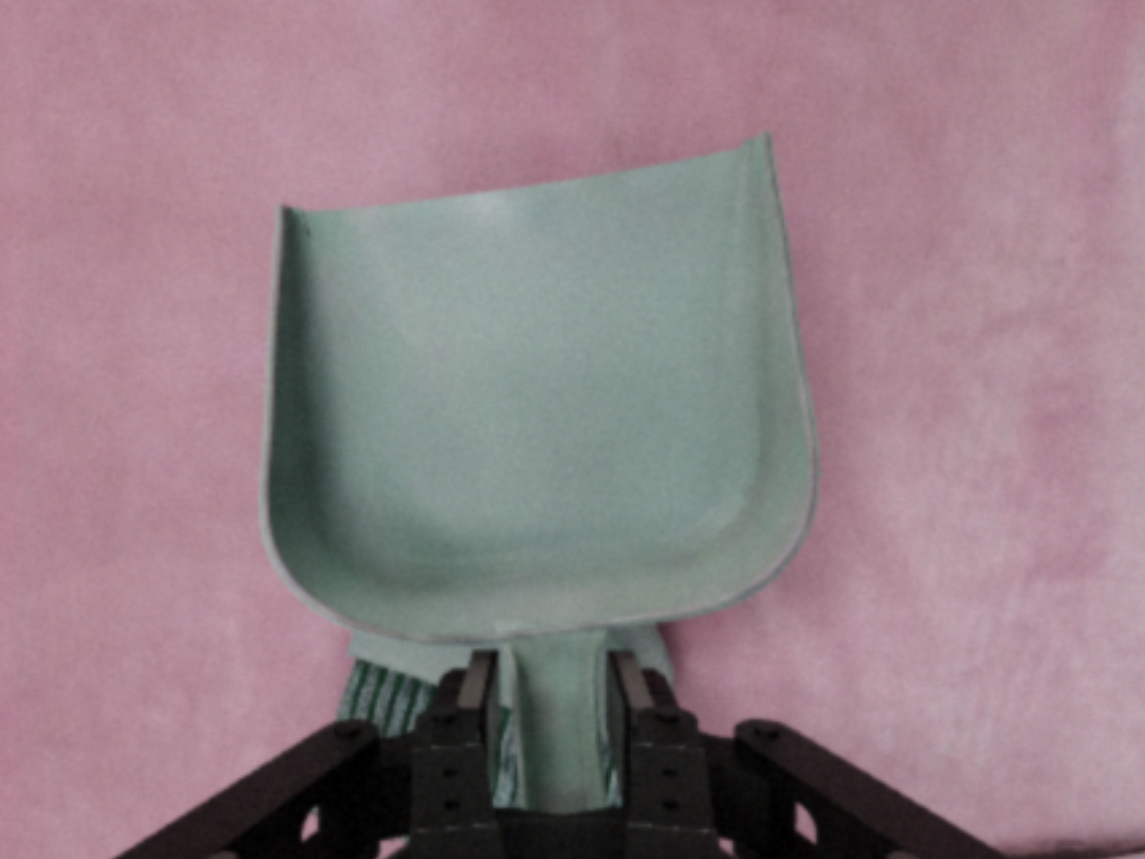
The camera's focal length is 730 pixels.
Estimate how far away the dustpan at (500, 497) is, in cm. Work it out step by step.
Real span ≈ 14.4 cm
Edge pixels: (261, 534), (818, 448)
Span in the image = sqrt((818 - 261)^2 + (534 - 448)^2) = 564 px
Distance from the camera = focal length * real span / span in the image = 730 * 14.4 / 564 = 18.6 cm
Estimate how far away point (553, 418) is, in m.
0.207
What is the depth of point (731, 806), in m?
0.137
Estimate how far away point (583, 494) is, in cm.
20.9
